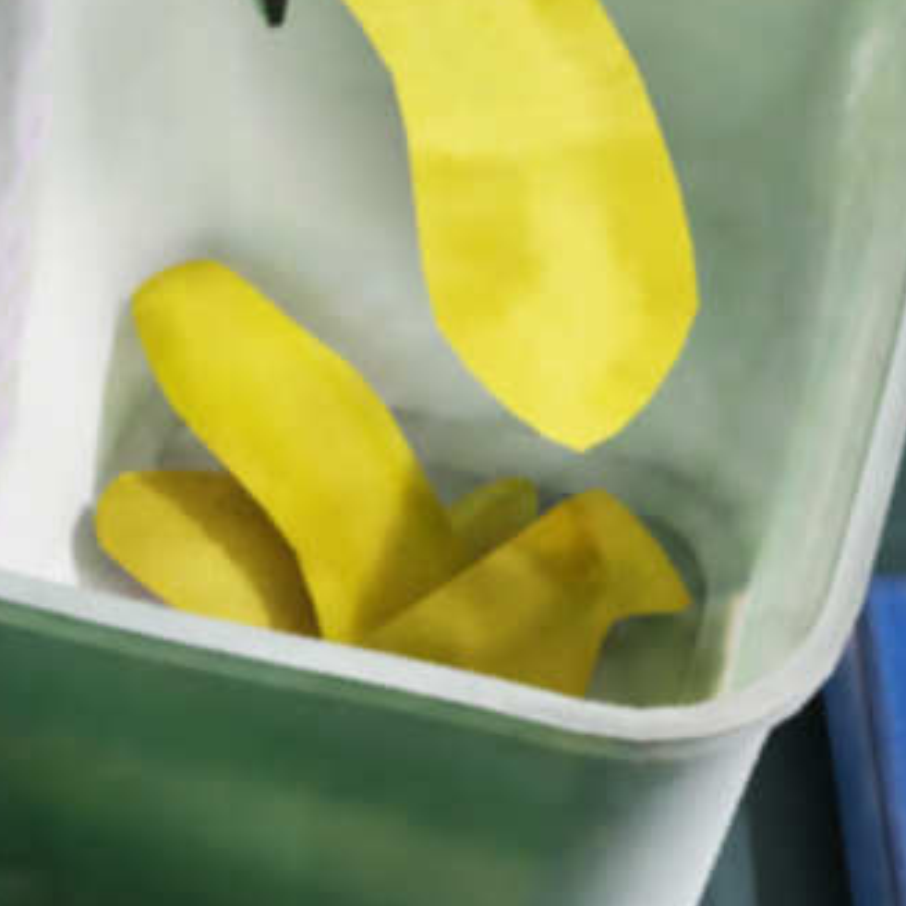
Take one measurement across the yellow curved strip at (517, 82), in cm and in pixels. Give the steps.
True size ≈ 2.5 cm
Edge pixels: (404, 123), (622, 45)
Size in pixels = sqrt((622 - 404)^2 + (123 - 45)^2) = 232 px
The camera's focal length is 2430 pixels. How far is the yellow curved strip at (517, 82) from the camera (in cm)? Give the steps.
Distance = focal length * true size / size in pixels = 2430 * 2.5 / 232 = 26.2 cm
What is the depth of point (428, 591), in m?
0.386
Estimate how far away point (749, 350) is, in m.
0.388
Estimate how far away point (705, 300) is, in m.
0.385
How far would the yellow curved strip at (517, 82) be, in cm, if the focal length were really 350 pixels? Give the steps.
Distance = focal length * true size / size in pixels = 350 * 2.5 / 232 = 3.8 cm
